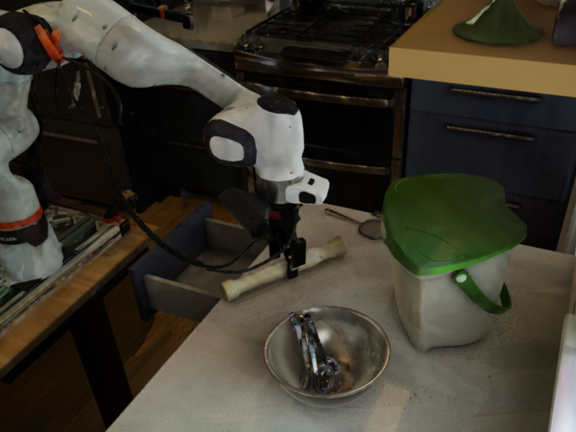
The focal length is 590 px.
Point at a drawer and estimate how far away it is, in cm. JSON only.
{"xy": [457, 137], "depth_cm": 239.1}
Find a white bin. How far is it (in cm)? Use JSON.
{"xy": [453, 267], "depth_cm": 86.3}
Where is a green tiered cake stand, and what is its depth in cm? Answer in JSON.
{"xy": [505, 16], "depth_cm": 71.4}
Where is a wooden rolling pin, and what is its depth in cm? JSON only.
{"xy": [235, 289], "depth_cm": 112.0}
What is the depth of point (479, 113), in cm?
230.3
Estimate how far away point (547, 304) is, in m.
1.12
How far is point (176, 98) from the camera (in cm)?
278.9
